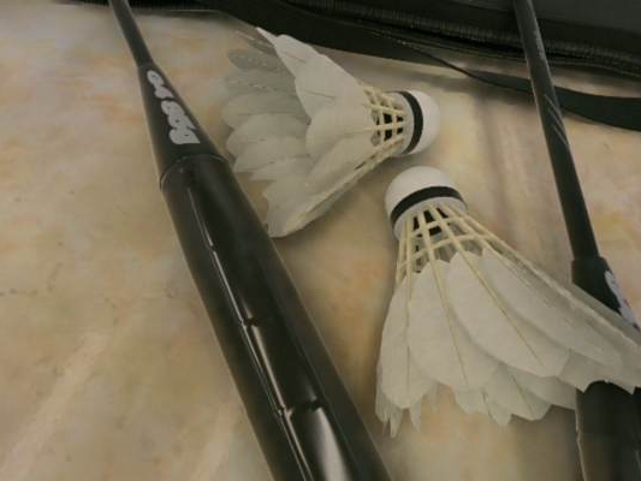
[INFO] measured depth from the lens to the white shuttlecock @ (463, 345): 7 cm
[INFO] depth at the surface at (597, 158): 18 cm
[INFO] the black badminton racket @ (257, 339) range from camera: 8 cm
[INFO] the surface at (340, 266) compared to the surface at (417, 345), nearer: the surface at (417, 345)
